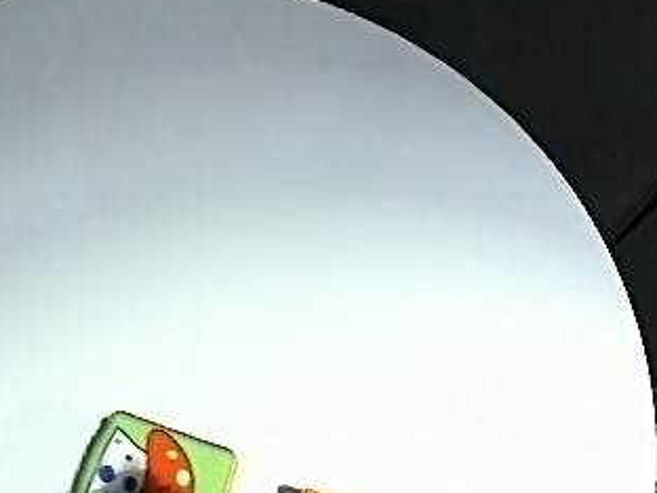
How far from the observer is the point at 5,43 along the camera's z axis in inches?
22.84

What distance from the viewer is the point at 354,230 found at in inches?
20.29

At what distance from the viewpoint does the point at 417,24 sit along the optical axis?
903 mm

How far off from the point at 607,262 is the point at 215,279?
41.5 cm

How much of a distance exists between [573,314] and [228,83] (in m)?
0.406

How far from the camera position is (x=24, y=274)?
40.9 cm

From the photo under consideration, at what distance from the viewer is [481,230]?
0.560 m

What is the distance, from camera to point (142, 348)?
0.398 m

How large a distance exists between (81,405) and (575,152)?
95.1cm

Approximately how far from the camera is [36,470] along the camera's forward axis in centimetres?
32.5

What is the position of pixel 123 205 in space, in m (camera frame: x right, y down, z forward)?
(-0.168, -0.037, 0.471)

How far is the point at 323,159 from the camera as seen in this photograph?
560 millimetres

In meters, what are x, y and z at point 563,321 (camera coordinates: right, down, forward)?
(0.222, 0.058, 0.525)

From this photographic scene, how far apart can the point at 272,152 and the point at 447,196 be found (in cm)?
17.2

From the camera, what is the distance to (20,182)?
46.2cm

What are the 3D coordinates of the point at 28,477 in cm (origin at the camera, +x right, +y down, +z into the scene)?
(-19.0, 14.7, 32.1)
